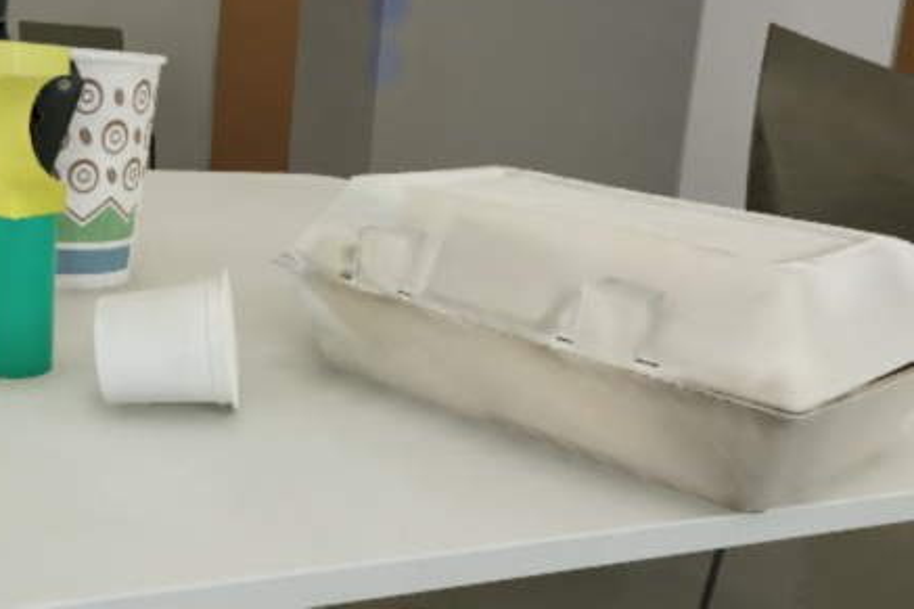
In reality, the small white cylinder is 0.05 m wide.
The real-world distance between the small white cylinder at pixel 185,356 and the white takeout container at pixel 515,287 is approximately 0.11 m.
The camera sees the white takeout container at a depth of 0.39 m.
